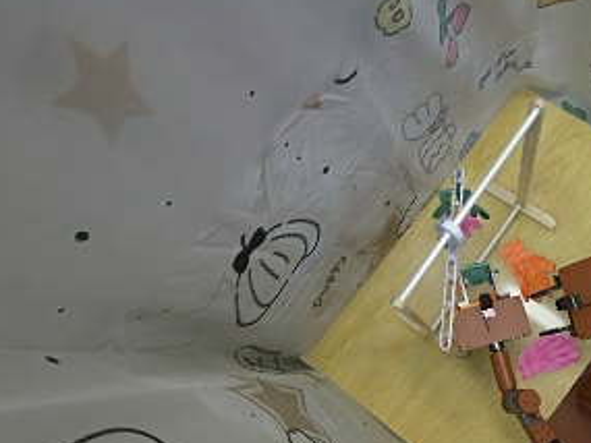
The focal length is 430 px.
Which is farther from the spot the photo was taken from, pixel (519, 272) or the white plastic hanger @ (457, 208)? pixel (519, 272)
46 cm — is the clothes rack @ (529, 141) closer than that to the camera? No.
How far away does pixel (502, 338) sit from the point where this was shot? (in cm) Leave out the unit. 77.6
Of the two, pixel (494, 170) and the orange glove @ (517, 255), which is closest to the camera? pixel (494, 170)
How far is the clothes rack @ (529, 141) from the white plastic hanger @ (457, 208)? (in cm) Leave out the unit. 19.4
Does the camera see pixel (521, 394) at a greater distance than the pink glove @ (558, 352)? No.
So how far away from us is pixel (515, 303) in this picture? (in cm) Leave out the unit. 79.3
Depth reading at pixel (548, 226)? (in cm) Leave out the unit. 99.4
